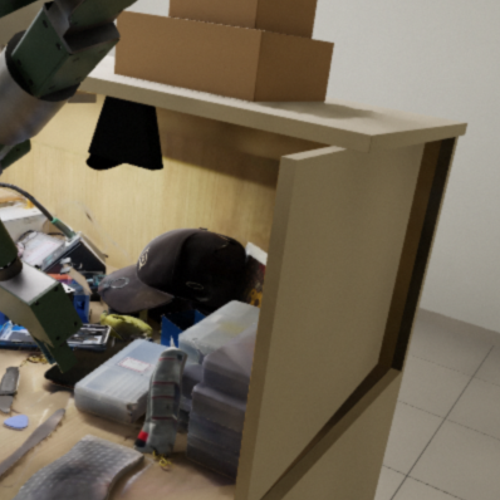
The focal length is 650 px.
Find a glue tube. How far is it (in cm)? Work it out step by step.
Position in the image: (156, 430)
Edges: (151, 453), (178, 349)
Size in the image = sqrt((178 - 151)^2 + (453 - 349)^2) = 107 px
True size ≈ 14.3 cm
Distance = focal length * true size / size in the image = 650 * 14.3 / 107 = 86.9 cm
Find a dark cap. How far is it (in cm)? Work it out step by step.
Position in the image: (177, 275)
Edges: (172, 229), (172, 306)
Size in the image = 306 - 229 = 77 px
True size ≈ 14.4 cm
Distance = focal length * true size / size in the image = 650 * 14.4 / 77 = 121.6 cm
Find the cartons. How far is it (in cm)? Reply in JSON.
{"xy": [254, 49], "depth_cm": 84.2}
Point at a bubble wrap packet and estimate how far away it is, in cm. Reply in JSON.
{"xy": [62, 496], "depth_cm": 72.6}
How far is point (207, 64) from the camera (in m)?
0.88
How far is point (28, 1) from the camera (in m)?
0.43
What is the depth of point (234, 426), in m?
0.79
